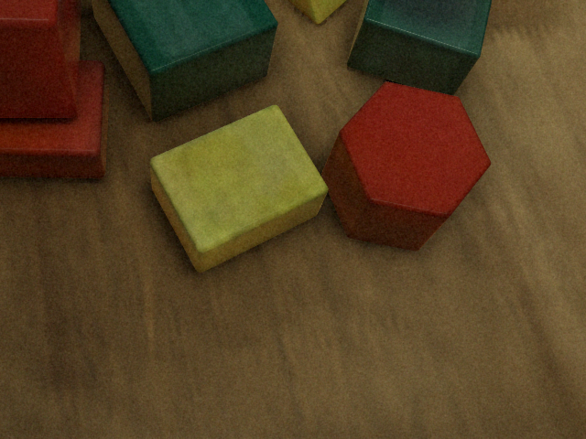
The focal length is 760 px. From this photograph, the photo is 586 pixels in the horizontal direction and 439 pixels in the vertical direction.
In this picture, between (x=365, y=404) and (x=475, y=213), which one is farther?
(x=475, y=213)

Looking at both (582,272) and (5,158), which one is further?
(582,272)

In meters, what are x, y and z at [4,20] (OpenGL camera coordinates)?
(-0.060, 0.041, -0.158)

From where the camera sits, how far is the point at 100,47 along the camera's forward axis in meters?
0.22

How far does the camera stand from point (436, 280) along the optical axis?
0.21m

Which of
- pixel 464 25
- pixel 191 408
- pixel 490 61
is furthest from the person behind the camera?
pixel 490 61

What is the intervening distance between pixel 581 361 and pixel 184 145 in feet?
0.40

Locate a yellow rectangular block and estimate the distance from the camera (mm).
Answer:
(205, 202), 189 mm

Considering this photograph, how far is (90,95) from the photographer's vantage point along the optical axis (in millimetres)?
198

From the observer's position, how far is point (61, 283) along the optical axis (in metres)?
0.20

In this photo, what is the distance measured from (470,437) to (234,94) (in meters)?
0.12

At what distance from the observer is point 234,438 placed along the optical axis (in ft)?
0.62

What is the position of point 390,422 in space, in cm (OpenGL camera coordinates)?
(2.5, -5.2, -19.6)

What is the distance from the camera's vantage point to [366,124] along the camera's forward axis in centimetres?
19.3

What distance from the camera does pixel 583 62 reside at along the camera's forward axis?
244 millimetres

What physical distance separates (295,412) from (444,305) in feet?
0.17

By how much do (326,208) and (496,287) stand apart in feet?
0.17

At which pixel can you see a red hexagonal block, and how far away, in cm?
[388, 187], 18.7 cm

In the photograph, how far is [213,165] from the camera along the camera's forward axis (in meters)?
0.19
